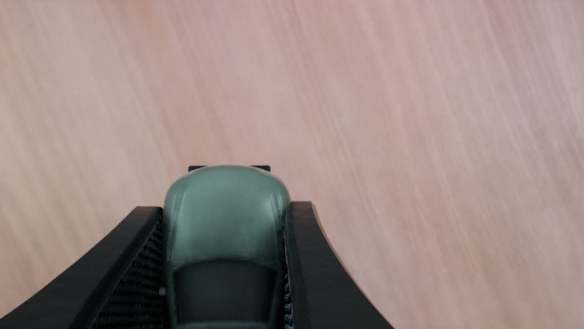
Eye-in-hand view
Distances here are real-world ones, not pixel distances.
direct distance pixel (264, 3)–pixel (454, 177) = 12.0cm
depth of pixel (571, 291) = 25.2cm
distance camera to pixel (264, 3) = 23.8cm
nearest to cam (pixel (454, 177)|pixel (211, 203)) = pixel (211, 203)
